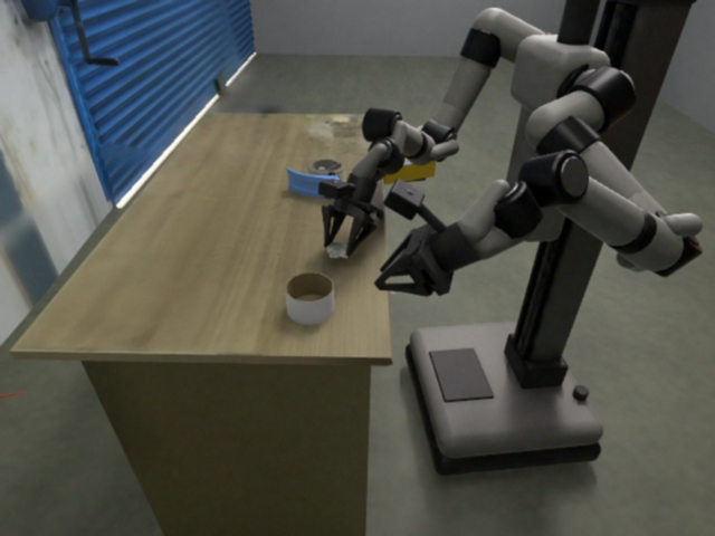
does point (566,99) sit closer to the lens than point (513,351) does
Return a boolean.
true
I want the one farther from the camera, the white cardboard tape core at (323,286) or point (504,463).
point (504,463)
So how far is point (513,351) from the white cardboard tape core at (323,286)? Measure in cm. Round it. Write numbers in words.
eighty-six centimetres
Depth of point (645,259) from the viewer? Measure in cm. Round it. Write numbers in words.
sixty-six centimetres
